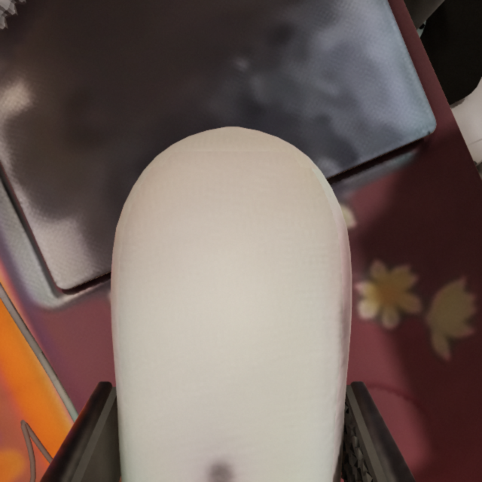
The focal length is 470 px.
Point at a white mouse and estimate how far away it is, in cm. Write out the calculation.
Location: (256, 343)
Edges: (110, 304), (351, 304)
Apparent size = 351 - 110 = 241 px
Actual size ≈ 5.8 cm
Depth = focal length * actual size / apparent size = 470 * 5.8 / 241 = 11.3 cm
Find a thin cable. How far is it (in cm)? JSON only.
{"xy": [56, 379], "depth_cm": 21.3}
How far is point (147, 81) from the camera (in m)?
0.199
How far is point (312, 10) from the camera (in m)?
0.197
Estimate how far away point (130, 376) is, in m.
0.111
